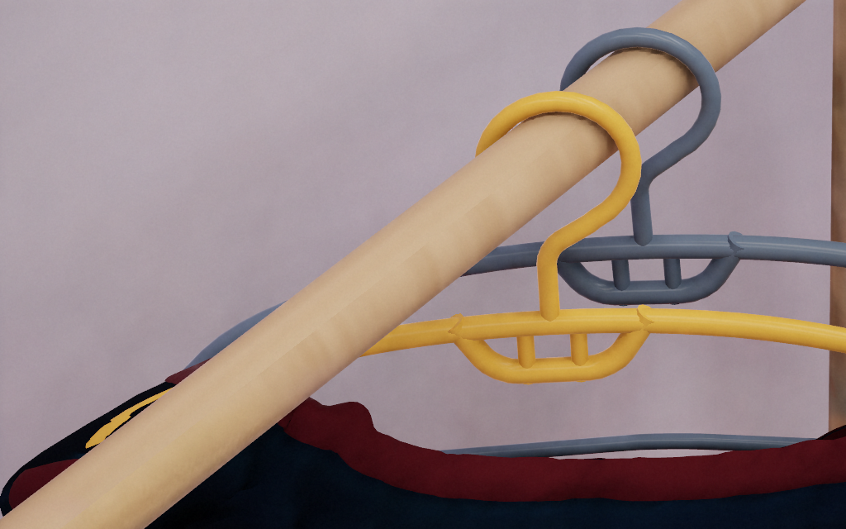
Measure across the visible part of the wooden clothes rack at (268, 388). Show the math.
Physical size ≈ 2.6 cm
Edges: (283, 303), (337, 374)
Apparent size = √((337 − 283)² + (374 − 303)²) = 89 px
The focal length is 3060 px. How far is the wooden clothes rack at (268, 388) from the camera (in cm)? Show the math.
Distance = focal length × physical size / apparent size = 3060 × 2.6 / 89 = 89.4 cm
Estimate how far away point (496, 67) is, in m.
1.251
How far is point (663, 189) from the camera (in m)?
1.342
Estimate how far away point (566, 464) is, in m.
1.052
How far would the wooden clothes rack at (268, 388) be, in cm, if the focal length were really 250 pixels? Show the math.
Distance = focal length × physical size / apparent size = 250 × 2.6 / 89 = 7.3 cm
